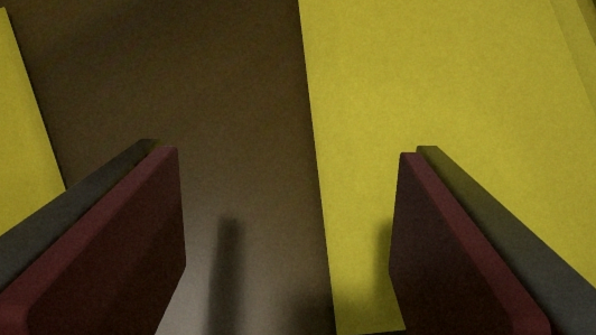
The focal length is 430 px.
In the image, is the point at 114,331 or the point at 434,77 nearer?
the point at 114,331

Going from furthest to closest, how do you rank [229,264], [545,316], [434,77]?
[434,77] > [229,264] > [545,316]

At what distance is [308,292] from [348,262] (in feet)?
0.046

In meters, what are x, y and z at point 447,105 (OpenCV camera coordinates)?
(0.049, -0.020, 0.139)

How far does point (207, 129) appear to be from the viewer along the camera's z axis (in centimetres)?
13.4

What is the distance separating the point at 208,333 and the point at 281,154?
5.4 centimetres

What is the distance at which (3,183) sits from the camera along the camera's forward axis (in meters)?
0.116

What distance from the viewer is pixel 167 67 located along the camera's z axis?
0.460 feet

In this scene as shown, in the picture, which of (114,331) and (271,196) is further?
(271,196)

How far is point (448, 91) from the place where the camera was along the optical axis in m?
0.141

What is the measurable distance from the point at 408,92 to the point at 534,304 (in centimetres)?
11.2

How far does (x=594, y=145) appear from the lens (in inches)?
5.51

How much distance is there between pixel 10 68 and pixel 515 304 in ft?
0.478

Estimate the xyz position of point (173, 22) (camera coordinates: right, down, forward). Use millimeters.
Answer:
(-43, -50, 147)

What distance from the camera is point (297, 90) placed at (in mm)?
142

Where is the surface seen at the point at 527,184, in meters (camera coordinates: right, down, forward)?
(0.071, 0.005, 0.132)

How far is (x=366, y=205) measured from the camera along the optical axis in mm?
124

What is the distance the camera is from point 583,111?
0.474ft

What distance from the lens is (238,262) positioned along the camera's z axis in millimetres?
121

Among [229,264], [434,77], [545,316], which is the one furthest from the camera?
[434,77]

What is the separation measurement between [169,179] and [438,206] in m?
0.040

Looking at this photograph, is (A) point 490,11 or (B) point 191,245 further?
(A) point 490,11

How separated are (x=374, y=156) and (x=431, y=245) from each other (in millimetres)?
79
